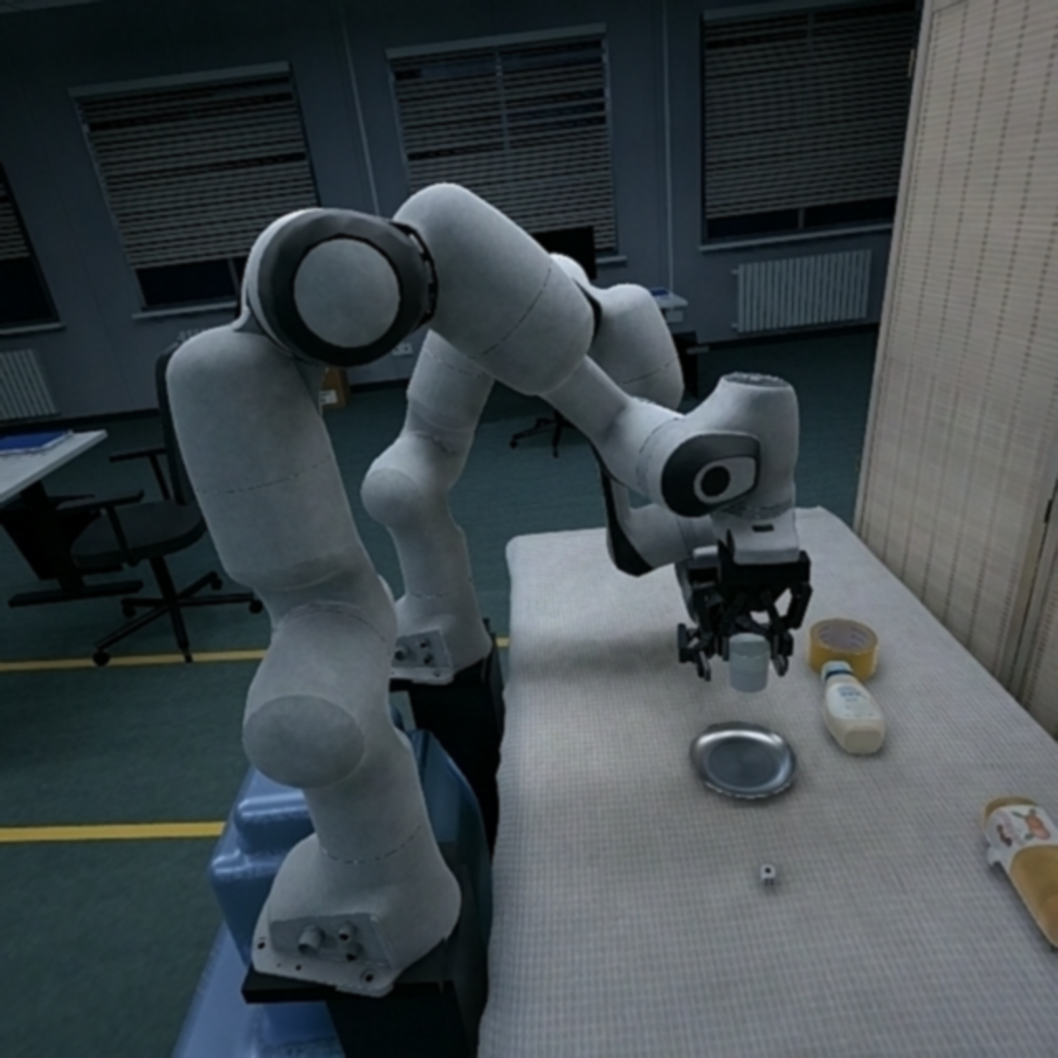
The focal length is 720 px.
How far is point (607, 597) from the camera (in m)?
1.379
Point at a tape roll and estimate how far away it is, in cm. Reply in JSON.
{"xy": [850, 647], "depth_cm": 114.4}
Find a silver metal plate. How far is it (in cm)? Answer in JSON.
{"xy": [741, 754], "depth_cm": 97.1}
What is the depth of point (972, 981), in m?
0.680
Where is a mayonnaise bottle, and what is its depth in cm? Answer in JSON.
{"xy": [857, 724], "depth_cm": 93.7}
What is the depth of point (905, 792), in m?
0.887
